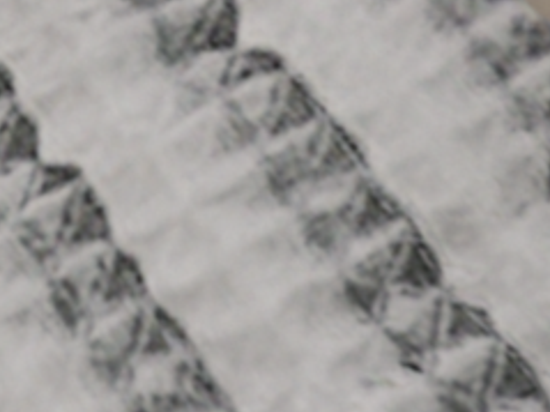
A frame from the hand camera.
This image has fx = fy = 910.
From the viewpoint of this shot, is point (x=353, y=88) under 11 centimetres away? No
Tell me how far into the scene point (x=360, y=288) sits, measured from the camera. 12.8 centimetres
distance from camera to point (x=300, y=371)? 12.4 centimetres
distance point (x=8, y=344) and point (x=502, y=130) 7.8 centimetres
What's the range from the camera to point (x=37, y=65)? 13.9 centimetres
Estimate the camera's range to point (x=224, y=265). 12.7 centimetres
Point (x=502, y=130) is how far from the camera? 14.0 centimetres
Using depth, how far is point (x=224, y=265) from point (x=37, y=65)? 4.4 centimetres
